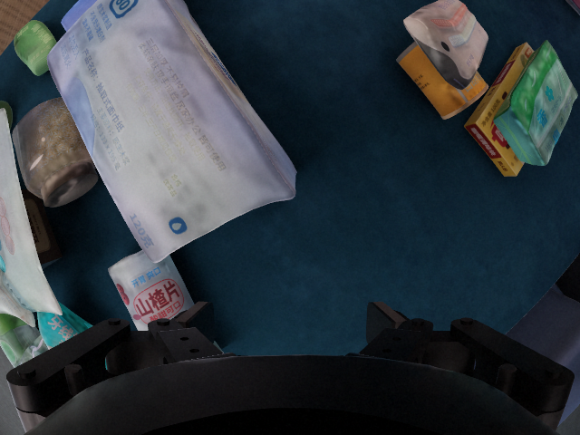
- Is the pale pink package near x=453, y=29 found on the right side of the jaws from the camera's view? Yes or no?
- Yes.
- How far forward, along the gripper's axis, is the green soft pack near x=542, y=99 from the tips of the jaws? Report lengths in centimeters. Use a full sentence.
- The forward offset of the green soft pack near x=542, y=99 from the gripper's fingertips along the gripper's pointing direction is 4.2 centimeters.
- whats the distance to the yellow curry box near x=521, y=53 from the gripper fingers
Report lengths in centimeters. Use a full sentence.
- The Euclidean distance from the gripper fingertips to the yellow curry box near x=521, y=53 is 35.8 centimeters.
- how much up/down does the arm need to go, in the gripper's own frame, to face the small green package near x=32, y=35 straight on
Report lengths in centimeters. Use a full sentence.
- From the hand camera's perspective, the small green package near x=32, y=35 is offset from the gripper centerline by 25.8 centimeters up.
- From where this photo was taken, how far away is the surface at x=439, y=159? Report lengths in centimeters. Use a full sentence.
- The surface at x=439, y=159 is at a depth of 25.9 centimeters.
